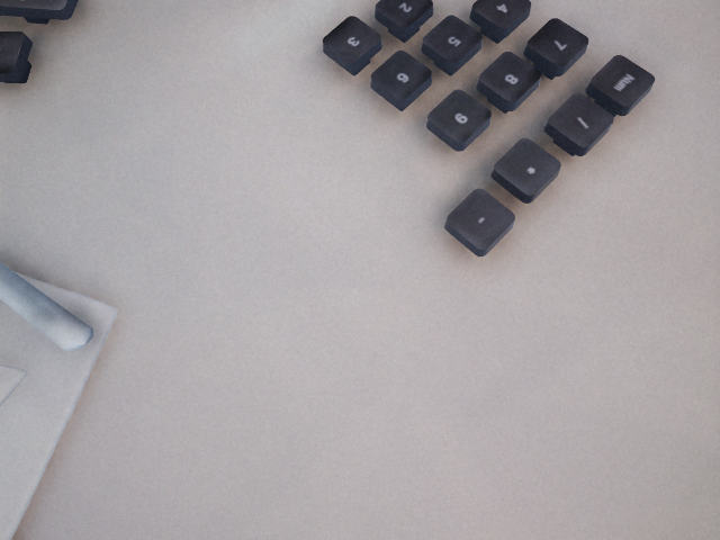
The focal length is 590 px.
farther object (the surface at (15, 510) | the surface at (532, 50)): The surface at (532, 50)
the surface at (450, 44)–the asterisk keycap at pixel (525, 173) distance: 0.053 m
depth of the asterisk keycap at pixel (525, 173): 0.174 m
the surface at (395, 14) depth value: 0.198 m
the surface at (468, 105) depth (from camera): 0.184 m
